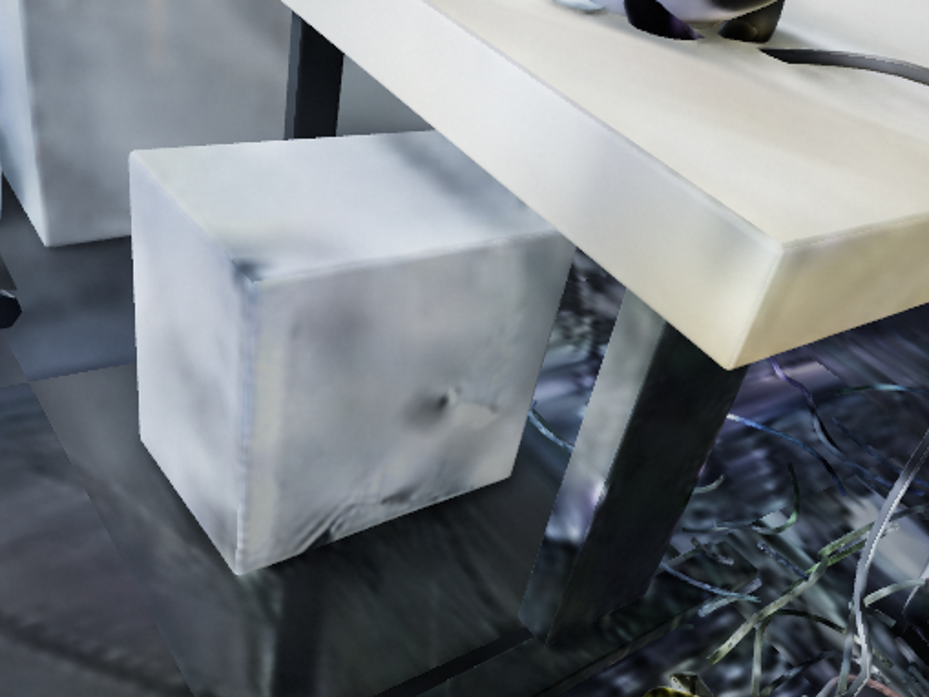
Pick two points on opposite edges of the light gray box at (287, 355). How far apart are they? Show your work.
Actual span ~ 46.5 cm
Endpoints: (137, 366), (549, 338)
Span in pixels = sqrt((549 - 137)**2 + (366 - 338)**2) = 413 px
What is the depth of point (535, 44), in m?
0.243
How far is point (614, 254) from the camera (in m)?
0.213
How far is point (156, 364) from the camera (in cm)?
101.1
